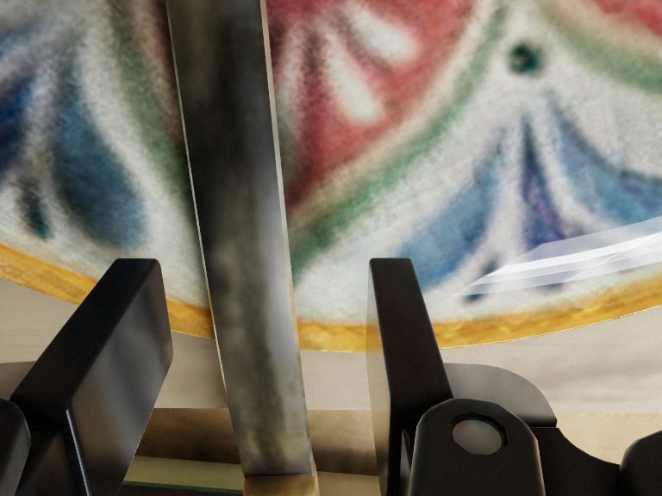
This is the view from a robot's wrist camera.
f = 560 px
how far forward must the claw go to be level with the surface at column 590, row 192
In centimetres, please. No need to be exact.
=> 1 cm
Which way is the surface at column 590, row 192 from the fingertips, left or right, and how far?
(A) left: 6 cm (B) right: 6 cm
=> (B) right: 6 cm
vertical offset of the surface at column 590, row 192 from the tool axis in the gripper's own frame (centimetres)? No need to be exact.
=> up: 2 cm
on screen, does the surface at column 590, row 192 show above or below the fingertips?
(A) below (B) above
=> (B) above
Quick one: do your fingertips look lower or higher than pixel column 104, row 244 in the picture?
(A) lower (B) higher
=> (A) lower
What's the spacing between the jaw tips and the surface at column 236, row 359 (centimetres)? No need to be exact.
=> 2 cm
